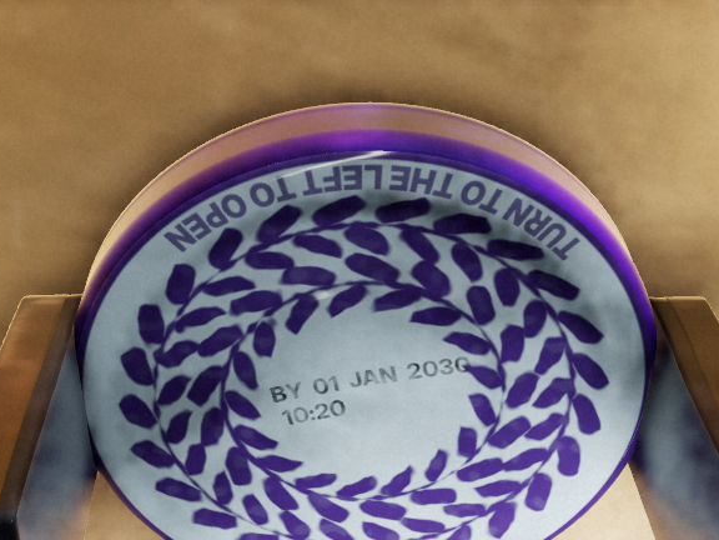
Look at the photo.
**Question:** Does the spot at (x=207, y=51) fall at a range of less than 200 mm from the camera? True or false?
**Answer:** true

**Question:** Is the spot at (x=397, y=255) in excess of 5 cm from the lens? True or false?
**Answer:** true

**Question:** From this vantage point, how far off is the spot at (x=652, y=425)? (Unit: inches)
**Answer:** roughly 5.0 in

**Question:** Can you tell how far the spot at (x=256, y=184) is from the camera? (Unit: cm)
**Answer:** roughly 11.1 cm

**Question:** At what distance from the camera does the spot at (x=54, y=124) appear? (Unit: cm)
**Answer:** roughly 12.3 cm

